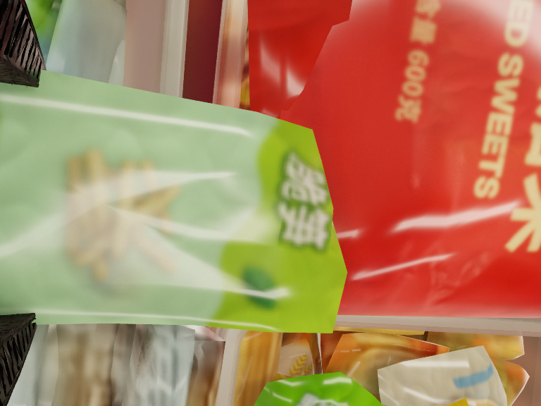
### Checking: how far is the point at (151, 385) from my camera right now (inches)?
Approx. 9.6 inches

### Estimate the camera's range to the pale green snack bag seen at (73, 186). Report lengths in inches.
Approx. 7.1 inches

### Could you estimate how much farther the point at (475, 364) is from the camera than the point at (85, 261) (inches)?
Approx. 9.0 inches

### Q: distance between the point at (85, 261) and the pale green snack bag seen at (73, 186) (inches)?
Approx. 0.9 inches

